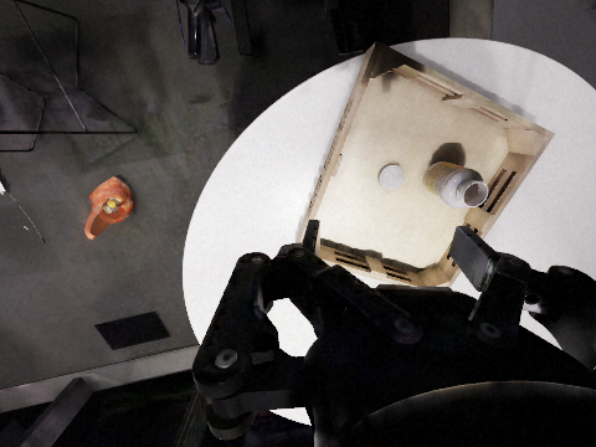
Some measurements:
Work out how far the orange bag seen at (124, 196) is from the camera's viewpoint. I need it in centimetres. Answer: The camera is 143.8 cm from the orange bag seen at (124, 196).
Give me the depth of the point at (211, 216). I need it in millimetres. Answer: It's roughly 418 mm from the lens.
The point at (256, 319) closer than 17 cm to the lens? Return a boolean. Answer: true
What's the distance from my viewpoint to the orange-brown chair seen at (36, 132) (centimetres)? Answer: Its depth is about 95.6 cm.
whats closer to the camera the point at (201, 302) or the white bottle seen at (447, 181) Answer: The white bottle seen at (447, 181) is closer.
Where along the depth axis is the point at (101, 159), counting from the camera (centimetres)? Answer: 143.6 cm, roughly.
